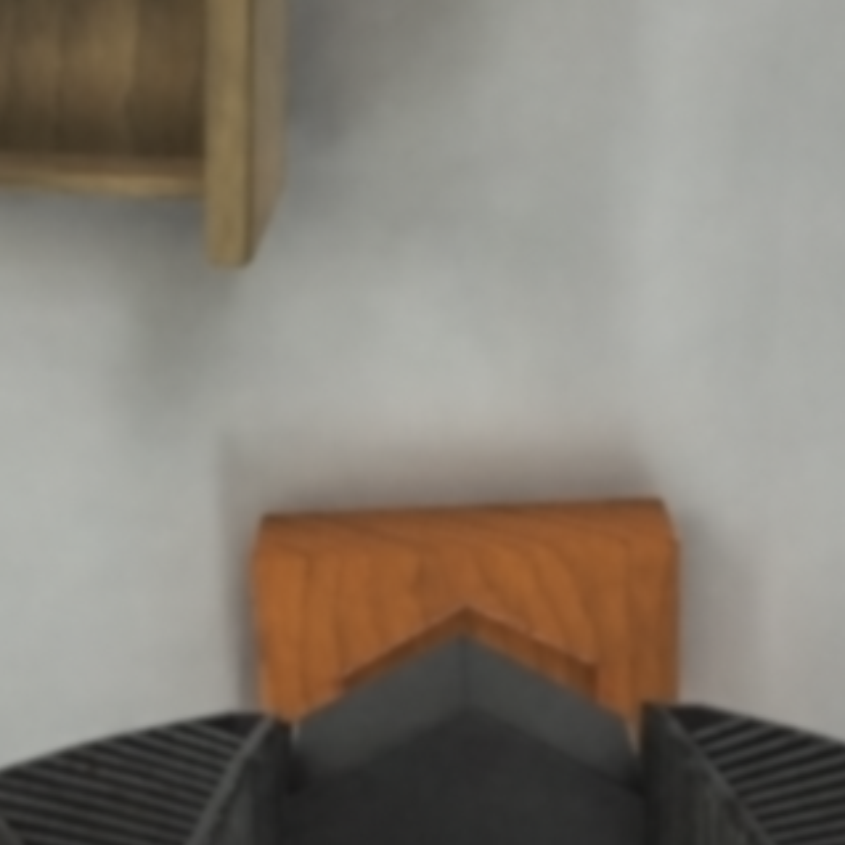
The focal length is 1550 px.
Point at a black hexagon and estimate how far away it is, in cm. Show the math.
Position in the image: (414, 806)
Edges: (286, 843), (645, 843)
Apparent span = 645 - 286 = 359 px
True span ~ 3.9 cm
Depth = focal length * true span / apparent span = 1550 * 3.9 / 359 = 16.8 cm
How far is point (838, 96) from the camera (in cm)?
23.3
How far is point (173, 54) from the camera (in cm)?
21.7
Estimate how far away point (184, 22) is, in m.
0.216
